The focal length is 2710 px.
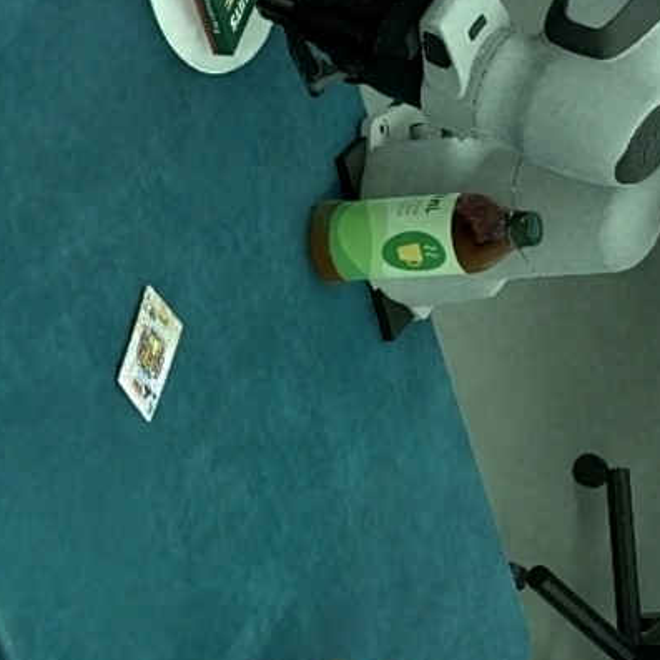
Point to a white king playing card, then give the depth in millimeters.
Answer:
(158,334), 1995 millimeters

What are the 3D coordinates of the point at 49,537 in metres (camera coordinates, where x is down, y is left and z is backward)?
(0.143, 0.194, -1.868)

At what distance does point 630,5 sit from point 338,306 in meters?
0.423

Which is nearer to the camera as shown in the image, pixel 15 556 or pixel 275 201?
pixel 15 556

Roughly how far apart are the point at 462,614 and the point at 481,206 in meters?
0.456

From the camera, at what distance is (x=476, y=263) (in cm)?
215.0

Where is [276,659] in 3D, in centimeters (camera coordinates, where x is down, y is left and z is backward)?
(26.0, 4.2, -213.6)

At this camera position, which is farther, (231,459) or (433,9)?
(231,459)

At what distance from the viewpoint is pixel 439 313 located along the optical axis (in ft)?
13.276

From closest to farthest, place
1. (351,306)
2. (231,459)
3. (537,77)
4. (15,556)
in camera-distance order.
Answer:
(15,556) → (537,77) → (231,459) → (351,306)

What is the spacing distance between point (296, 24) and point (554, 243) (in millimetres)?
301

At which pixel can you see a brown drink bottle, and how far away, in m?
(428, 225), 2.154 m

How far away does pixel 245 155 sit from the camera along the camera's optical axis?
212.8 cm

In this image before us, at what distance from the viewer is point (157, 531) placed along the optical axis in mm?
1991

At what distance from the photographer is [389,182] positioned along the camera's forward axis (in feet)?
7.432

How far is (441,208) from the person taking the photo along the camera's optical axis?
7.069ft

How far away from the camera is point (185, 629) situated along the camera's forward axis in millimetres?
2019

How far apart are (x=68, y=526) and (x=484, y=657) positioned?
68.3cm

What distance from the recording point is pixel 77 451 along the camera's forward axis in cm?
190.4
